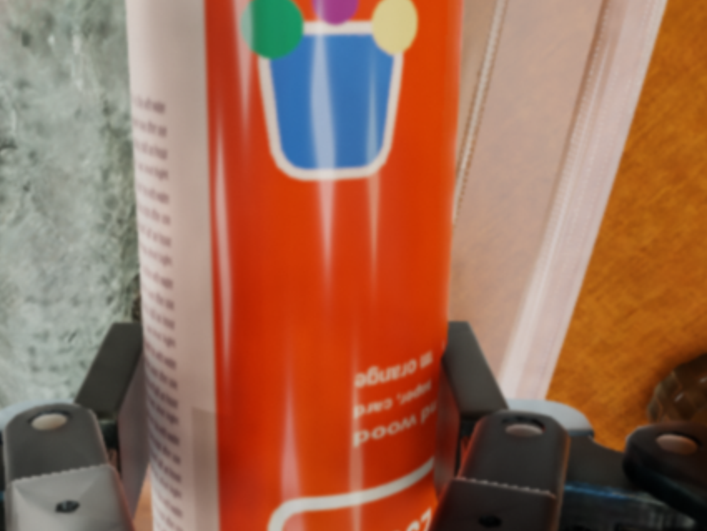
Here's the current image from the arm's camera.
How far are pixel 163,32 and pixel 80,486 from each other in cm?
6.1

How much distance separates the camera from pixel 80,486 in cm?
10.1

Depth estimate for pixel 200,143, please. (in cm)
13.2

